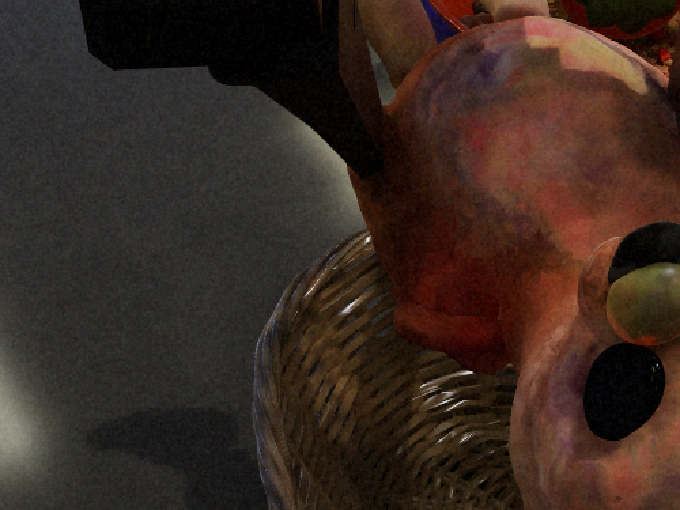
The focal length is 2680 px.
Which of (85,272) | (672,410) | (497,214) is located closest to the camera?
(672,410)

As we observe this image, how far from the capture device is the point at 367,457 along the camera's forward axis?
75.7cm

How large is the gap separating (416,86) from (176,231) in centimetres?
20.8

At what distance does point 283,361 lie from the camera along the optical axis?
710mm

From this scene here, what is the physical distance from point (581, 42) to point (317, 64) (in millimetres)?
75

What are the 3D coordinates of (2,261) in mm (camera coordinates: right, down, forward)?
(-103, 2, 821)

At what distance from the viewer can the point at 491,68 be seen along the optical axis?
62.2 centimetres

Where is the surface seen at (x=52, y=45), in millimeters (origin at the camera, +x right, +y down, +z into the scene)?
(-97, -71, 906)

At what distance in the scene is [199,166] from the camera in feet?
2.810

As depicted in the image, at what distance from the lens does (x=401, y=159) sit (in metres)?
0.634

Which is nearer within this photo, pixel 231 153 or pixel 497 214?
pixel 497 214

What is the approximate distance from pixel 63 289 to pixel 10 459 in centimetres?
7.3

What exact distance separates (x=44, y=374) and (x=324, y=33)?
22.8cm

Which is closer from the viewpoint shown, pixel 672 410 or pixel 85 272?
pixel 672 410

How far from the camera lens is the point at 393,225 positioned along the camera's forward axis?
2.076ft

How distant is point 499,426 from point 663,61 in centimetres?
17.2

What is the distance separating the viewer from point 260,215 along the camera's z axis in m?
0.838

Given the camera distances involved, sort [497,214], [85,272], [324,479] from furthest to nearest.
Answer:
1. [85,272]
2. [324,479]
3. [497,214]

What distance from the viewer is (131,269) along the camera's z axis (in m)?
0.818

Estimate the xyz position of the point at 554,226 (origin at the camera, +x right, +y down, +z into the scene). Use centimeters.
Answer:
(4.8, -0.6, 60.2)

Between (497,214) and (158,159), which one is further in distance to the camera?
(158,159)

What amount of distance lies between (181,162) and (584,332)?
30.7 centimetres

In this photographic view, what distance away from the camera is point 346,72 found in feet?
1.941
